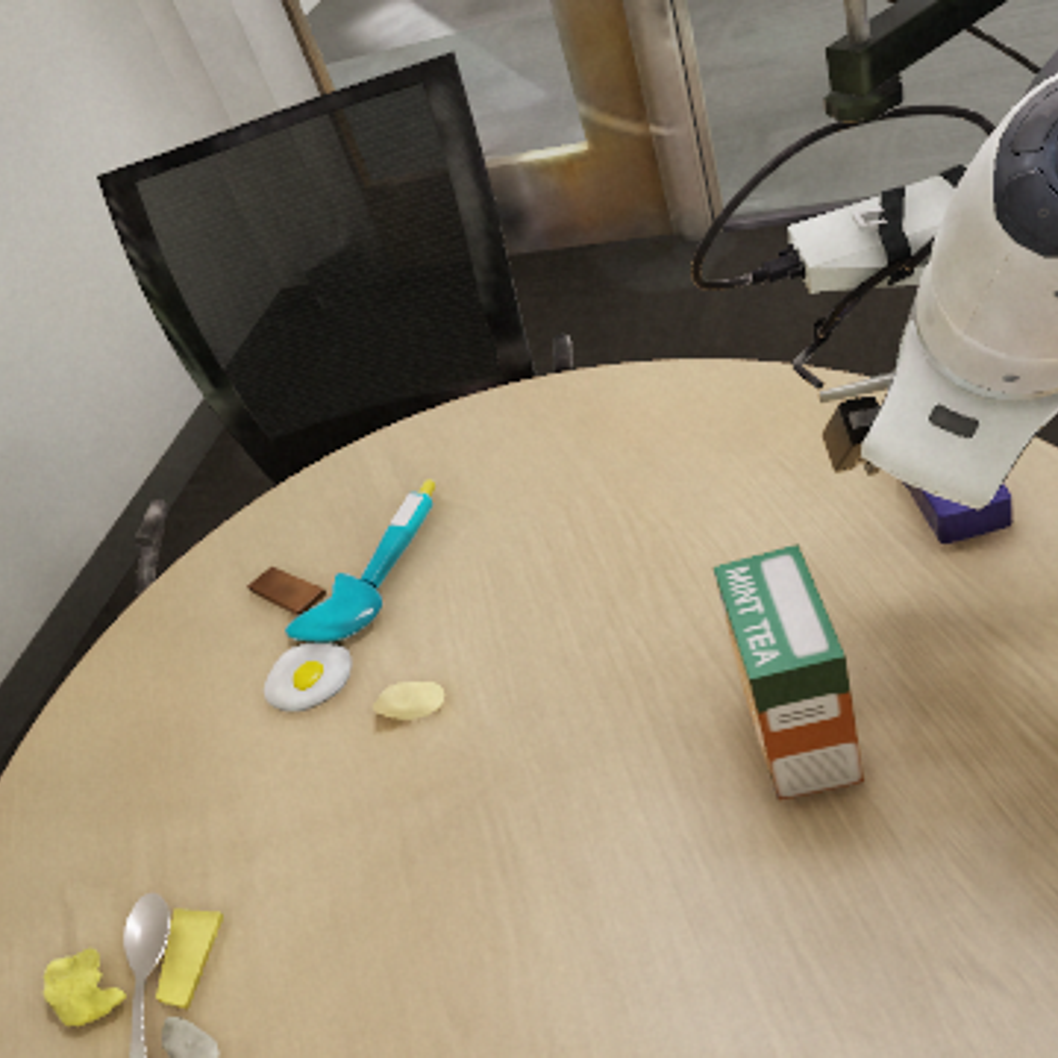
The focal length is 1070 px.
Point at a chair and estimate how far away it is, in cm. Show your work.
Position in the image: (333, 251)
Edge pixels: (166, 337), (499, 217)
Size in the image = sqrt((499 - 166)^2 + (337 - 217)^2) = 354 px
True size ≈ 45.6 cm
Depth = focal length * true size / size in the image = 1070 * 45.6 / 354 = 137.8 cm
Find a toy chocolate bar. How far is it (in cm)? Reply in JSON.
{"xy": [298, 601], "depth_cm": 94.2}
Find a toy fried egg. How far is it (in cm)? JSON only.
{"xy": [295, 677], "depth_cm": 87.1}
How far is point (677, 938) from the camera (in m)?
0.62
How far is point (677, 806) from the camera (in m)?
0.68
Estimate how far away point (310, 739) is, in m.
0.83
